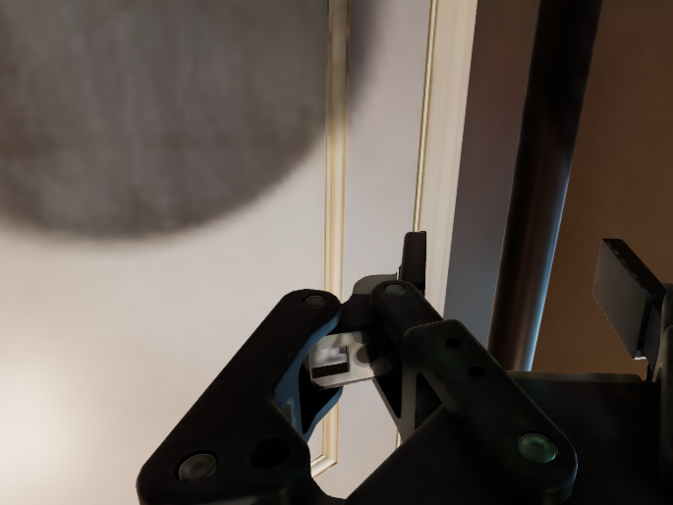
Which is further off, the spot at (525, 481) or the spot at (317, 295)?
=> The more distant is the spot at (317, 295).
Which is further off, the spot at (563, 476) or the spot at (37, 501)?
=> The more distant is the spot at (37, 501).
Which is further off, the spot at (194, 358) or the spot at (487, 408)?
=> The more distant is the spot at (194, 358).
What distance is the spot at (54, 323) from the camera at? (in mm)
=> Close to 403 mm.
How far is the spot at (317, 295) away from the spot at (563, 476)? (in mm)
=> Best guess: 69 mm.
